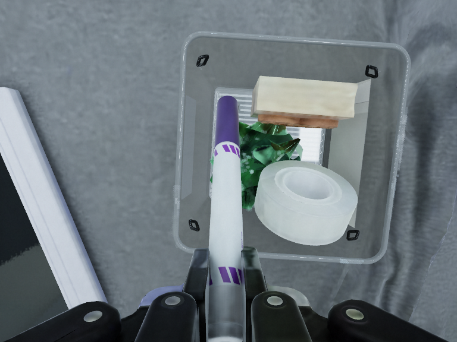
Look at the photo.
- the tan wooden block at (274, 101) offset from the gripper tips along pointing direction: 39 millimeters.
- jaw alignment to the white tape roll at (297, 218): Right: 34 millimeters / up: 17 millimeters.
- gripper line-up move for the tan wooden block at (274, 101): Right: 25 millimeters / up: 74 millimeters.
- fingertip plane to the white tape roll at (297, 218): 21 millimeters.
